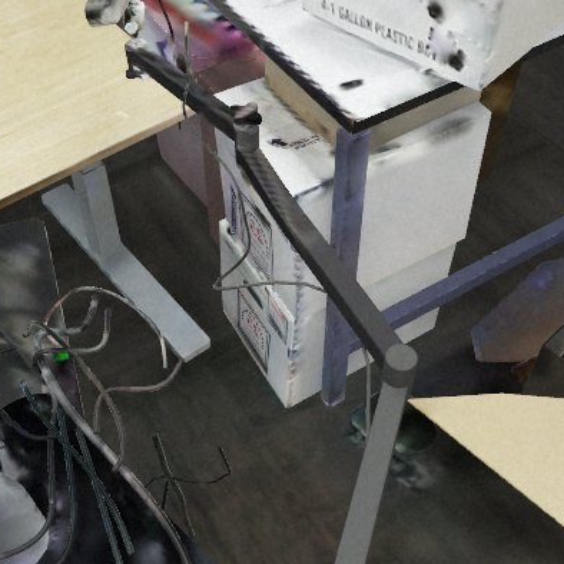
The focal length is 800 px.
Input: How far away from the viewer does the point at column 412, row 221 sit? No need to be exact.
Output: 5 ft
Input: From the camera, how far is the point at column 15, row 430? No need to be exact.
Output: 3 ft
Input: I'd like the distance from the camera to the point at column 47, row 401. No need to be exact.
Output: 3 ft
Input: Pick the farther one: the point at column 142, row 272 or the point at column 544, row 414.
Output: the point at column 142, row 272
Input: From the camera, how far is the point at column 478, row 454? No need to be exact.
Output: 5 ft
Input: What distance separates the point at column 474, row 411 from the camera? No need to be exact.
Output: 5 ft
